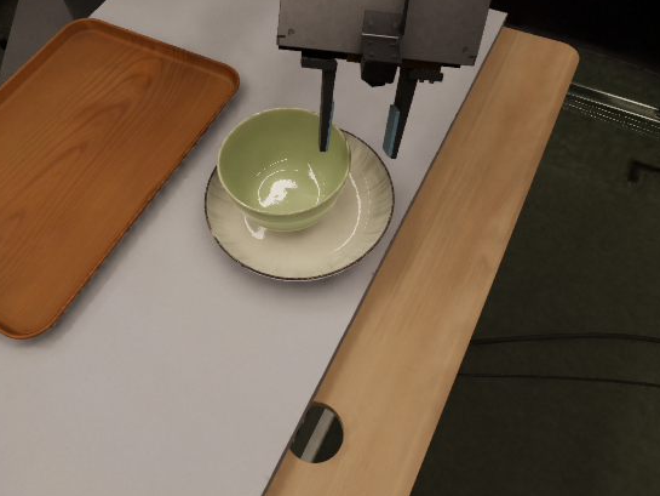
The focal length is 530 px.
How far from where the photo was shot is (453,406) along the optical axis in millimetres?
1087

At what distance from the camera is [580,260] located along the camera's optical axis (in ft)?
4.114

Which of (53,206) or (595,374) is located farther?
(595,374)

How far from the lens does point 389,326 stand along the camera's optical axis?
498 mm

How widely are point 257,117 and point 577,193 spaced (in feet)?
3.509

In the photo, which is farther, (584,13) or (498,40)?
(584,13)

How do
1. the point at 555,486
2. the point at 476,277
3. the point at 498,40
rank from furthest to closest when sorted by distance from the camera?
the point at 555,486 → the point at 498,40 → the point at 476,277

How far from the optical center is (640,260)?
4.121 feet

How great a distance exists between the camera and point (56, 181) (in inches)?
21.54

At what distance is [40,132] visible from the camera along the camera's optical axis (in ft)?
1.904

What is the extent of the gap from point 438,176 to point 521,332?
69.9 centimetres

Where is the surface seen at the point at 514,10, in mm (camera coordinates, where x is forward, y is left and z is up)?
(1600, -530, 690)

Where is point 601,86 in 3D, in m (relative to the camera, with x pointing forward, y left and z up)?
(1.516, -0.730, 0.437)

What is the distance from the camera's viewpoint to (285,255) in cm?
50.2

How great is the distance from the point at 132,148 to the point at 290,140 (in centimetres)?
18.3

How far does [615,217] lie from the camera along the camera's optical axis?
1310 millimetres

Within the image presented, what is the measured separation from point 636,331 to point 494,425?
37.3 cm
